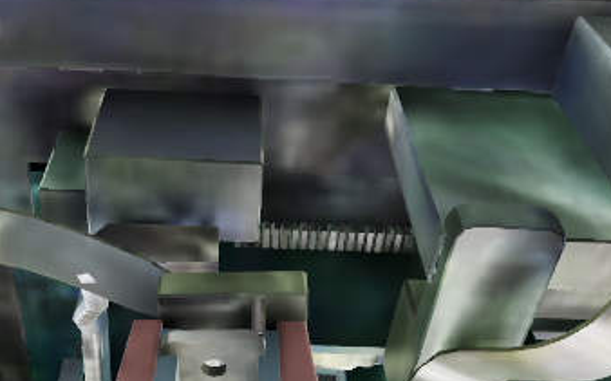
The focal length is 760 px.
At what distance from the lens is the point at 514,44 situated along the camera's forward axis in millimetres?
129

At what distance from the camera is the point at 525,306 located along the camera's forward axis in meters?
0.119

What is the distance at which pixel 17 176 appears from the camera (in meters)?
0.156

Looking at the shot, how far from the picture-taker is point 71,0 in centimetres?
11.8

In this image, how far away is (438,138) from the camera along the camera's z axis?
13.5 cm

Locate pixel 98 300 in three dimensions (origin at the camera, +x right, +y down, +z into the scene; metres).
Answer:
(-0.037, 0.019, 0.132)

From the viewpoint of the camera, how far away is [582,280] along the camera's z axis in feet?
0.396

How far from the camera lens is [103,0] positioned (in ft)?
0.390

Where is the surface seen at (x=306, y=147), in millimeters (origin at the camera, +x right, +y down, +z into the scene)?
(0, -9, 156)

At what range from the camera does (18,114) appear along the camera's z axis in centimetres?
14.7

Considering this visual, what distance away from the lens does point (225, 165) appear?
0.129 metres

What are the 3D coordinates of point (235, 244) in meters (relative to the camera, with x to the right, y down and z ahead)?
(-0.015, 0.012, 0.165)
